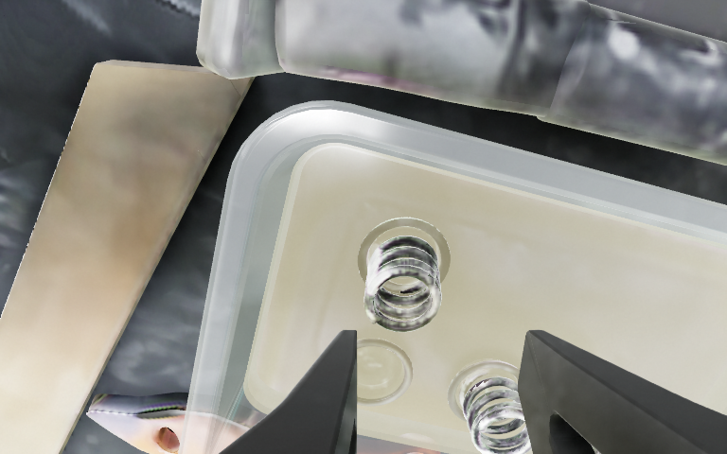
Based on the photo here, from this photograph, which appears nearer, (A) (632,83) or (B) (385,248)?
(A) (632,83)

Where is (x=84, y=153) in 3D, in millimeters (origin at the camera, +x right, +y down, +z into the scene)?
(-68, -18, 116)

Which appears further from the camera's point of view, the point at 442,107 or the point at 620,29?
the point at 442,107

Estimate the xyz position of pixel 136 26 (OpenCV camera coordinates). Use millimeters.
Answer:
(-54, -48, 112)

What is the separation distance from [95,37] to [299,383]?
0.101 meters

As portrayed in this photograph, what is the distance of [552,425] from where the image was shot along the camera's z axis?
0.247 feet

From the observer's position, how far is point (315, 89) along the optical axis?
0.386 feet

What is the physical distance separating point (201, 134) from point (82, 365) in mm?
82

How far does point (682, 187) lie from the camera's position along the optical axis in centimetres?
12.8

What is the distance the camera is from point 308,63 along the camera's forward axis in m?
0.073

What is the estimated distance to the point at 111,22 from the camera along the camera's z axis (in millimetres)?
111

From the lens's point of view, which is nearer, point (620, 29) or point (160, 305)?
point (620, 29)

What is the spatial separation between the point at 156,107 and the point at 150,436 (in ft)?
0.346

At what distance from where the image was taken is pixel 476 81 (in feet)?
0.255

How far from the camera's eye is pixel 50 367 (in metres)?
0.141

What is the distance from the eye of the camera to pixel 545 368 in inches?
3.01

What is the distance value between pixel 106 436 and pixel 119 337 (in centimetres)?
4.5
